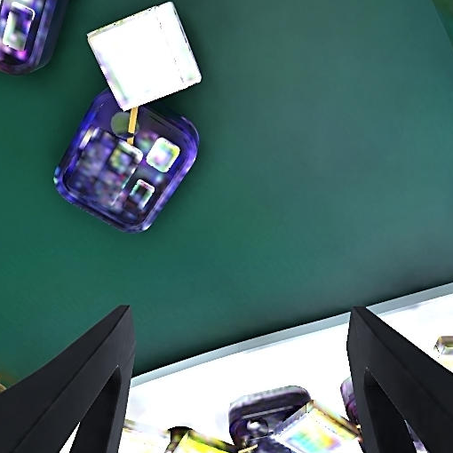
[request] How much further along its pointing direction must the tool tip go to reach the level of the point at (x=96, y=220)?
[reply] around 71mm
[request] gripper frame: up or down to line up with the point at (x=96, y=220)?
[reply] down
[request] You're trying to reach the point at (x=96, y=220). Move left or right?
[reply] left
